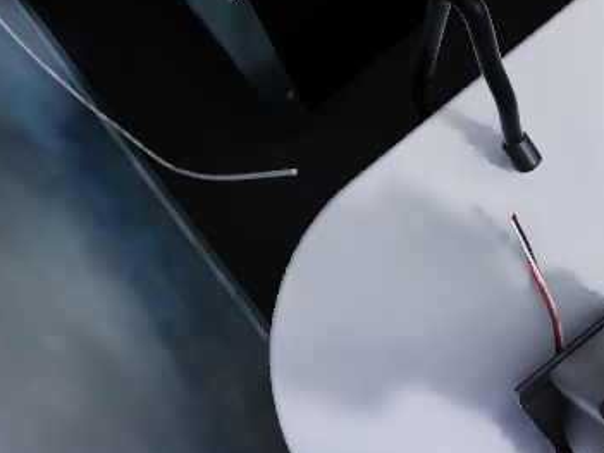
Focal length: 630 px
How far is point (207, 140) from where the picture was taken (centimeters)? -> 63 cm
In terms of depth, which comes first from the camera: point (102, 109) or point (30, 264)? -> point (30, 264)
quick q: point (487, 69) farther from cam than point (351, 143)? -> no
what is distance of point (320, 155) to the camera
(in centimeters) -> 62 cm
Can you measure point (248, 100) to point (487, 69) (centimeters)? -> 44 cm
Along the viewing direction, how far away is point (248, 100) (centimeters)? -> 63 cm
